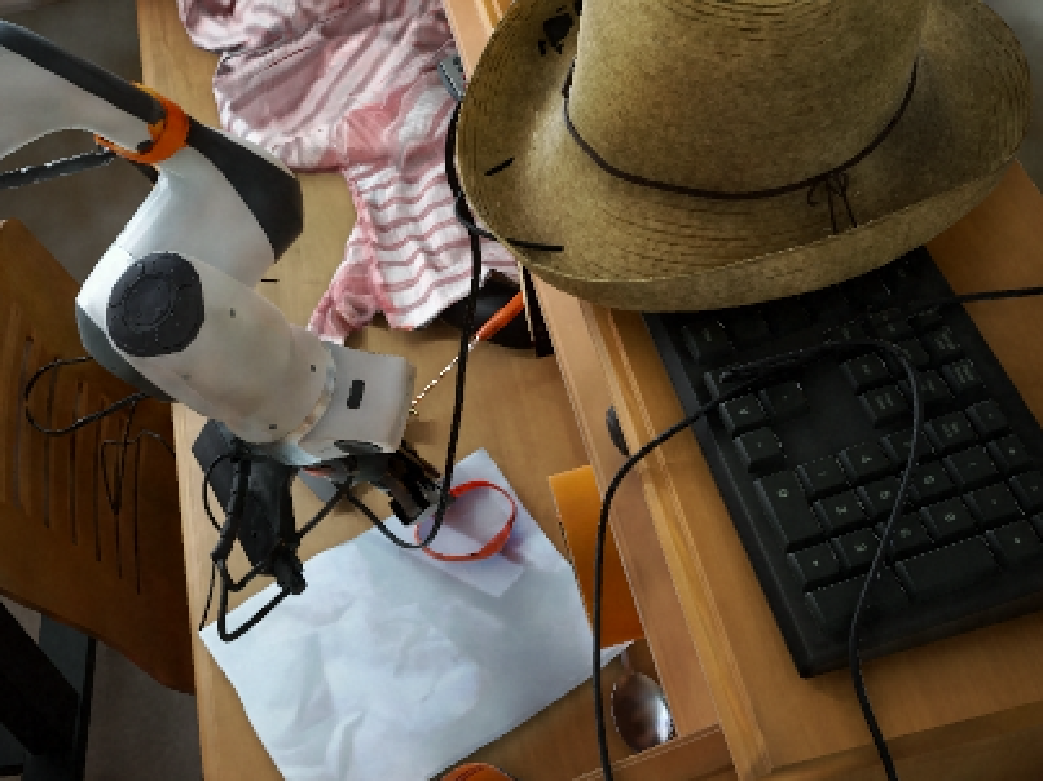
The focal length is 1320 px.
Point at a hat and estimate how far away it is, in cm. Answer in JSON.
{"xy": [650, 94], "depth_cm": 59.9}
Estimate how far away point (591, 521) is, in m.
0.81
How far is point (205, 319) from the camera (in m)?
0.80
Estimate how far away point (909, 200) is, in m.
0.63
